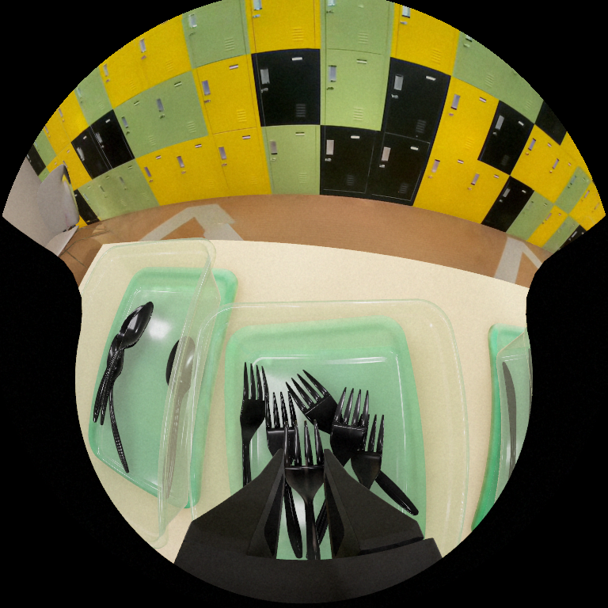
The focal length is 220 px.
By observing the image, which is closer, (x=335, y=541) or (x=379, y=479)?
(x=335, y=541)

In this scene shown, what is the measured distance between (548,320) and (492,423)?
0.23 meters

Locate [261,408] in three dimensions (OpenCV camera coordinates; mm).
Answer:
(-30, 74, 141)

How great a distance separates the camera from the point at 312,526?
8.9cm

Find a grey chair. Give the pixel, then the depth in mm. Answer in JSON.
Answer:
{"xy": [74, 216], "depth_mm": 777}

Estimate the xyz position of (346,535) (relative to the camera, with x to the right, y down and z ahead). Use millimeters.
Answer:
(14, 76, 41)

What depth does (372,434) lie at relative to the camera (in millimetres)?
124

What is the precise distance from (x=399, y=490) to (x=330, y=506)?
0.07 metres

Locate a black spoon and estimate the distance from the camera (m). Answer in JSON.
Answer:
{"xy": [142, 317], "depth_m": 0.176}

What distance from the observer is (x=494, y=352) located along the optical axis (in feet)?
0.51

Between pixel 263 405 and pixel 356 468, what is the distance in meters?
0.08

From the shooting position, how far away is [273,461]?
0.09m

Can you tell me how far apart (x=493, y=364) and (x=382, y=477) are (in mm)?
153

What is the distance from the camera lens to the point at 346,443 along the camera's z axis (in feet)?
0.41

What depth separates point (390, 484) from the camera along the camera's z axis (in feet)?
0.35

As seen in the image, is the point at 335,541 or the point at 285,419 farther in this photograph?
the point at 285,419

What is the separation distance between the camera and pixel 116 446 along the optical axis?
0.12m

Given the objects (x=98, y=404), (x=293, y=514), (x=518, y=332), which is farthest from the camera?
(x=518, y=332)

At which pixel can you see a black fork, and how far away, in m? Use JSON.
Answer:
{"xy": [310, 473], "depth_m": 0.096}

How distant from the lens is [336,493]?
0.198ft
